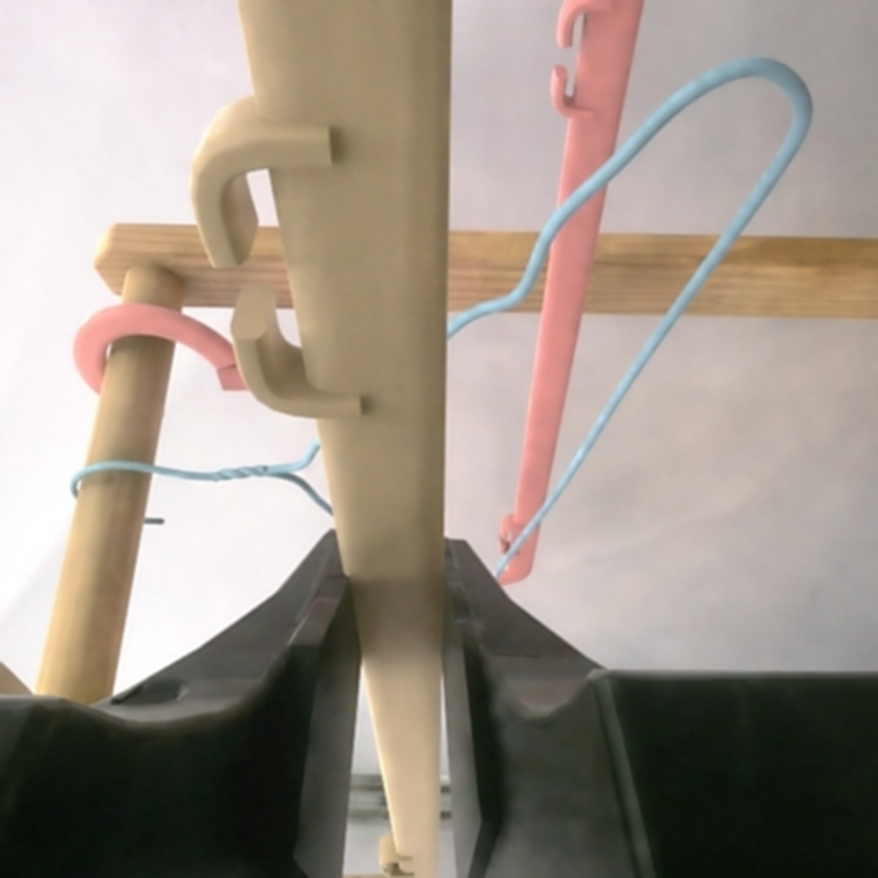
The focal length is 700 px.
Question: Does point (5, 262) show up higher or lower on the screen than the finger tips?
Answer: Higher

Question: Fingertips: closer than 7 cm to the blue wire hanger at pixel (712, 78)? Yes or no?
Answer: No

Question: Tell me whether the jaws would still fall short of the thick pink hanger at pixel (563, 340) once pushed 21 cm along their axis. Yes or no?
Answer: No

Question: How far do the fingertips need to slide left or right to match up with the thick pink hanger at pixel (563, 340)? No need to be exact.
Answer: 6 cm right

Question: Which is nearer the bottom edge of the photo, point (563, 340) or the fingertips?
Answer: The fingertips

